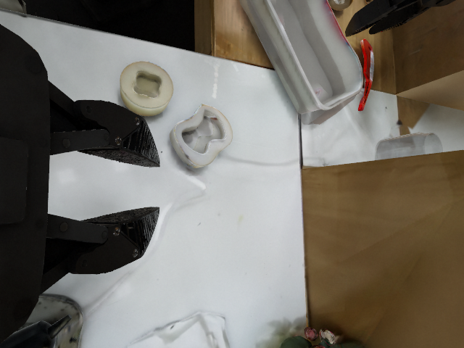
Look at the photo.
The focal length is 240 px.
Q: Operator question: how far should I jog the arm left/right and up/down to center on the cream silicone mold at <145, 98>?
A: left by 0.059 m and up by 0.115 m
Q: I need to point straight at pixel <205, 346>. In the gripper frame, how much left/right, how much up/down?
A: right by 0.008 m and down by 0.224 m
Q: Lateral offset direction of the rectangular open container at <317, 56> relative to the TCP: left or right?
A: right
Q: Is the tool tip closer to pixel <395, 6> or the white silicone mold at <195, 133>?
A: the white silicone mold at <195, 133>
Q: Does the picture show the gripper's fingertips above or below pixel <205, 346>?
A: above
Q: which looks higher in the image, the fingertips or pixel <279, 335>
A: the fingertips
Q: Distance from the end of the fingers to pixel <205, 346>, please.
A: 0.269 m
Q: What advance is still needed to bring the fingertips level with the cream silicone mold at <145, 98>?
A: 0.090 m
